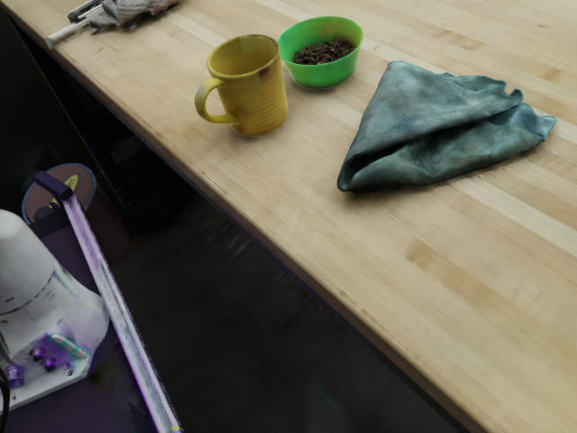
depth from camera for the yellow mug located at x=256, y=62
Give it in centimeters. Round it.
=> 68
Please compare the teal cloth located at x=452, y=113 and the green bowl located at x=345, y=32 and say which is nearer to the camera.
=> teal cloth
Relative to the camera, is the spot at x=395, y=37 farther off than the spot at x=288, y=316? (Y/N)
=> N.
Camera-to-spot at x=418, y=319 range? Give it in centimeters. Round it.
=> 47
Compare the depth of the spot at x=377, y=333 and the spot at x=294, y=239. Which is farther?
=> spot at x=294, y=239
